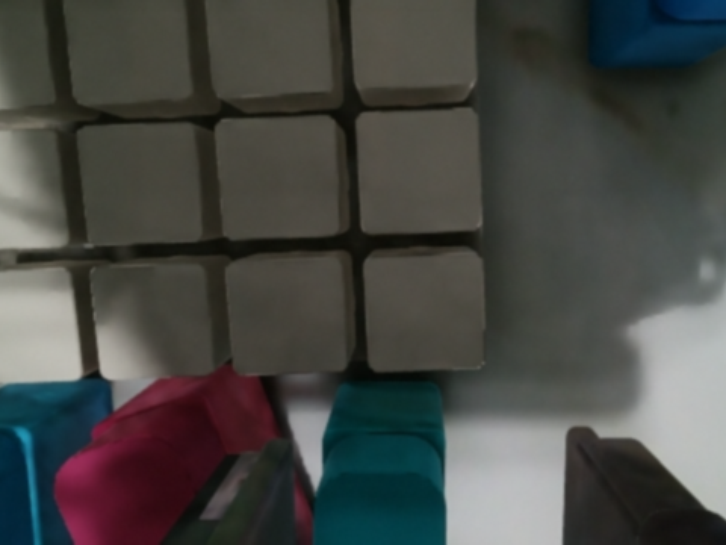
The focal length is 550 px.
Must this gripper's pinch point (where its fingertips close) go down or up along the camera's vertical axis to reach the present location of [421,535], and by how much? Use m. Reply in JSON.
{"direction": "down", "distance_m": 0.021}

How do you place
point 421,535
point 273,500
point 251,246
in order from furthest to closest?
point 251,246 → point 421,535 → point 273,500

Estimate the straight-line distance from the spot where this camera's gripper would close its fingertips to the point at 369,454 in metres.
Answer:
0.042

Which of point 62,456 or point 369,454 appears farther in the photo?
point 62,456

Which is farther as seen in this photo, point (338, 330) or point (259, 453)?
point (338, 330)

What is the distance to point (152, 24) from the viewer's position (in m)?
0.126

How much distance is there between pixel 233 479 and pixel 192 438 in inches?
2.40

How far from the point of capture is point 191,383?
0.493ft

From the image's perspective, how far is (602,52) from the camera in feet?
0.480

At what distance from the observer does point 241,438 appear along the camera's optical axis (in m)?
0.150

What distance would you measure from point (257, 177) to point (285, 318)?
0.033 m

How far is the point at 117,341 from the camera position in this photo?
13.4 centimetres

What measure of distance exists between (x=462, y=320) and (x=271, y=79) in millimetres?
69

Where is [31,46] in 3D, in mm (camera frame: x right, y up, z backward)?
(-74, 51, -130)

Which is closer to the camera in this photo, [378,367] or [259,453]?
[259,453]

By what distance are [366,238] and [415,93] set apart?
0.039m

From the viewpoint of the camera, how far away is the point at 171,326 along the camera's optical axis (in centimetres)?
13.3

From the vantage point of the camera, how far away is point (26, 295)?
135mm

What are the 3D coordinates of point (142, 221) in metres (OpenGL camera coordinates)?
(-0.050, 0.012, -0.131)

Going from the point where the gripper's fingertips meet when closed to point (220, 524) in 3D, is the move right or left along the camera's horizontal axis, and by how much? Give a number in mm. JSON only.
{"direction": "left", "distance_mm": 26}

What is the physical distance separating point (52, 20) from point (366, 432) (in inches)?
4.75

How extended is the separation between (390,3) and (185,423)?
0.105 meters

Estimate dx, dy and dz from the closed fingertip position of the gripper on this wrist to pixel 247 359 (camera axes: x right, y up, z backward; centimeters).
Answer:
(-3.7, 1.6, -4.6)

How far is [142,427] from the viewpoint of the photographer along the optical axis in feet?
0.413

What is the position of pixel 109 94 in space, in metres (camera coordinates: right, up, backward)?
(-0.057, 0.040, -0.129)

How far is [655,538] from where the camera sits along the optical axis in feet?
0.157

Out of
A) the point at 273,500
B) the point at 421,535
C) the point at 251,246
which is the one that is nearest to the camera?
the point at 273,500
